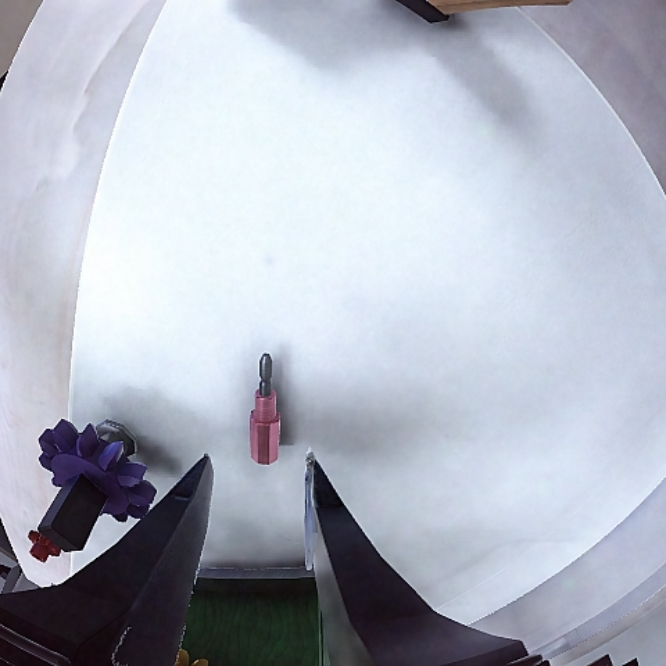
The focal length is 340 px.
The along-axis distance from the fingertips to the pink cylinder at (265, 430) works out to 1.1 cm.
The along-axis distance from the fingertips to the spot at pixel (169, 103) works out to 2.4 cm.
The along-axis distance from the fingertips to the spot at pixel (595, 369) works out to 1.9 cm.
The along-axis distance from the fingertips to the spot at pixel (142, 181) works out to 2.4 cm.
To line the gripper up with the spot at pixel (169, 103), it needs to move 2.2 cm to the left.
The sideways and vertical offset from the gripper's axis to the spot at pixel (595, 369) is 14.4 cm to the right and 1.9 cm up.
